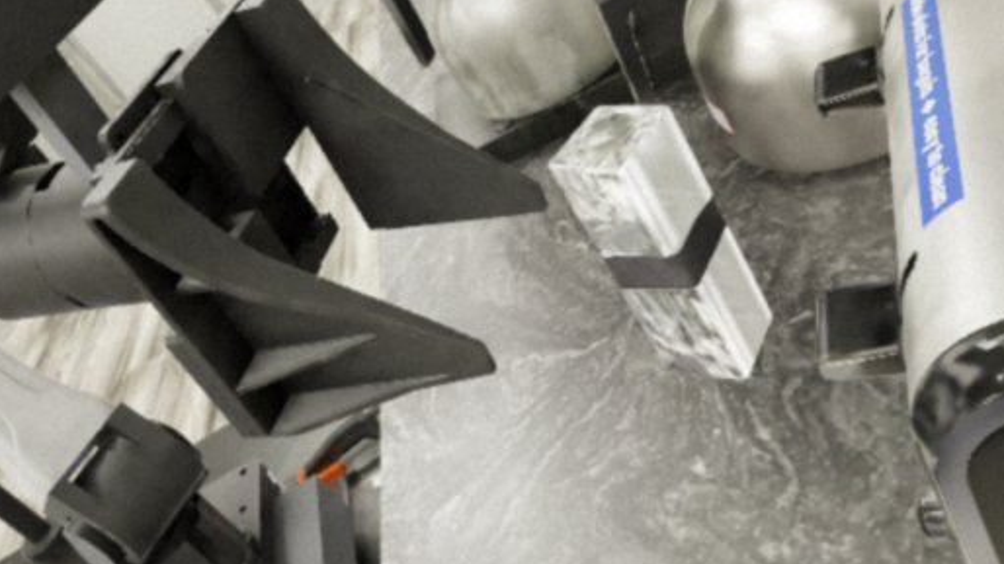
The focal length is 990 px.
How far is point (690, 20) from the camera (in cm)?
60.9
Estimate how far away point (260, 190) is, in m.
0.34
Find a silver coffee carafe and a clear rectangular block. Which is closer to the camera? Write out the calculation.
Silver coffee carafe: at (520, 34), depth: about 77.3 cm
Clear rectangular block: at (702, 282), depth: about 48.0 cm
Comparison: 48.0 < 77.3
Closer: clear rectangular block
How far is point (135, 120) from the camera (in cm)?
30.6
